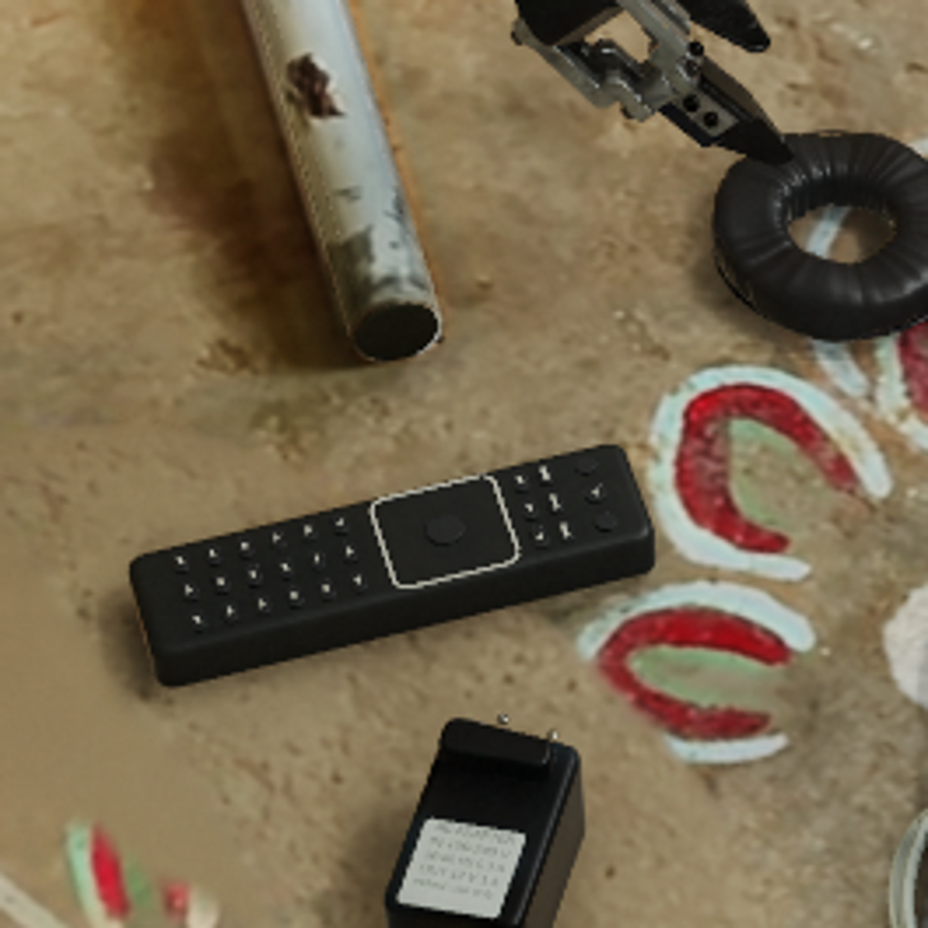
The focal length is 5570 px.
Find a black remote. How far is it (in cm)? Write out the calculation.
Position in the image: (453, 572)
Opposite edges: (140, 625), (643, 504)
Span in pixels = √((643 - 140)² + (625 - 504)²) = 517 px
Physical span ≈ 15.8 cm
Distance from the camera = focal length · physical span / span in pixels = 5570 · 15.8 / 517 = 170.2 cm
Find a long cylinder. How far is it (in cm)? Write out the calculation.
Position in the image: (309, 26)
Opposite edges: (280, 100), (371, 74)
Span in pixels = √((371 - 280)² + (100 - 74)²) = 95 px
Physical span ≈ 3.1 cm
Distance from the camera = focal length · physical span / span in pixels = 5570 · 3.1 / 95 = 181.8 cm
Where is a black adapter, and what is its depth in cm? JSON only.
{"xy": [516, 866], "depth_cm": 160.1}
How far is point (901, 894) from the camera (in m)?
1.63
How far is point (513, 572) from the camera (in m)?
1.70
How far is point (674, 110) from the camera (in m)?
1.74
